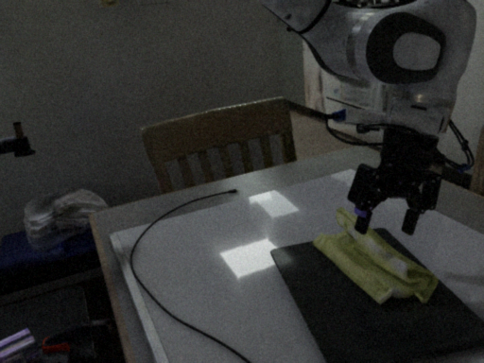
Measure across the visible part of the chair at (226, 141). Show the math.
Physical span ≈ 42.6 cm
Endpoints: (148, 161), (292, 125)
Span in the image = √((292 - 148)² + (161 - 125)²) = 148 px
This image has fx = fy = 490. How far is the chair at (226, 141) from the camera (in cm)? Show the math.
Depth = focal length × physical span / span in the image = 490 × 42.6 / 148 = 141.0 cm
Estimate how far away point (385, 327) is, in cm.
64.1
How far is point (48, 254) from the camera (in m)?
1.605
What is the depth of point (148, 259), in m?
0.894
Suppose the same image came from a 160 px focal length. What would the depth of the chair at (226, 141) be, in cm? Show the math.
Depth = focal length × physical span / span in the image = 160 × 42.6 / 148 = 46.1 cm
